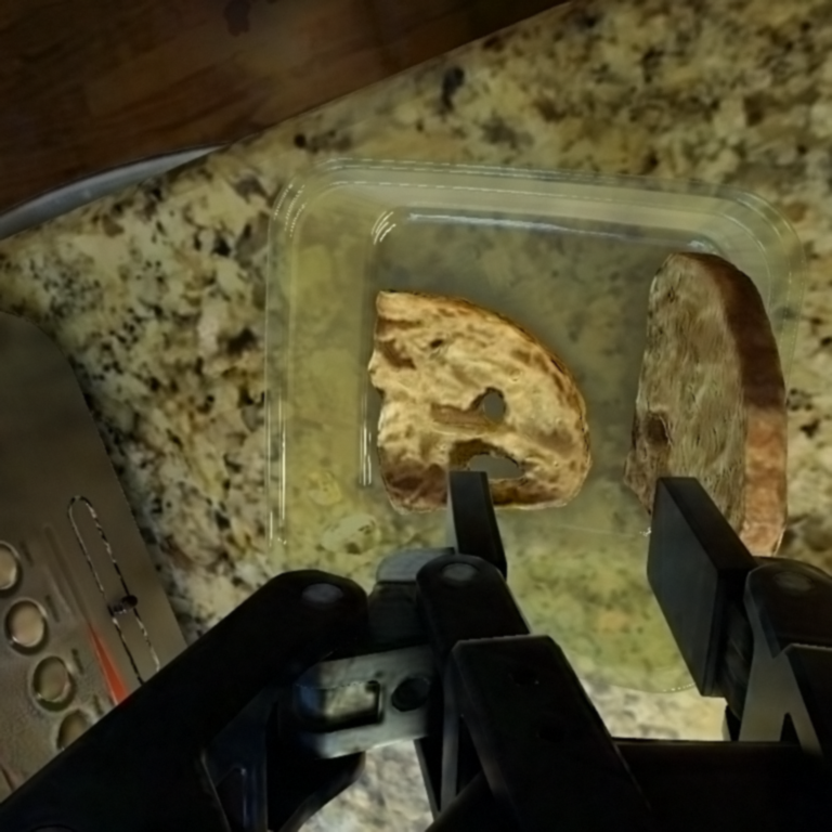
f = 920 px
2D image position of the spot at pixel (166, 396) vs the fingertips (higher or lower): Higher
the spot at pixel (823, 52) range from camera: 11.4 inches
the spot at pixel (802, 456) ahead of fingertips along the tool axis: 5.8 inches
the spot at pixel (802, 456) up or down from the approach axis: Down
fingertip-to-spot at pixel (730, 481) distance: 3.9 inches
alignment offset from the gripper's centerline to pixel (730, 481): Right: 2.3 inches, down: 1.0 inches
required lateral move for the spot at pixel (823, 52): Right
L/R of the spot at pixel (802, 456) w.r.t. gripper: Right
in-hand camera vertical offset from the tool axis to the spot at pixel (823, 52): Up: 3.5 inches
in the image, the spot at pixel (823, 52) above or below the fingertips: Above
